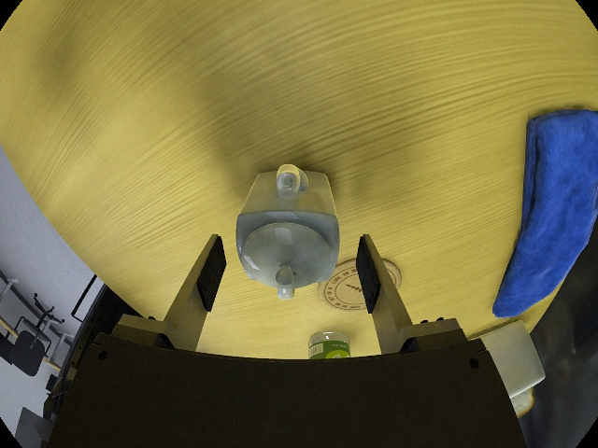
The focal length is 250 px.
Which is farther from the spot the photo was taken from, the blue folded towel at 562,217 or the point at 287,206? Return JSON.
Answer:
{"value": "blue folded towel at 562,217"}
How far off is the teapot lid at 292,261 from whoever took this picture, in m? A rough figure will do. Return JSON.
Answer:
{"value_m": 0.14}
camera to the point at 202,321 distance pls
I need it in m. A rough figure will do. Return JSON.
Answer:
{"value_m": 0.12}
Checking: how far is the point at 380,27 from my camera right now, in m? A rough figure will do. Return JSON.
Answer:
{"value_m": 0.12}
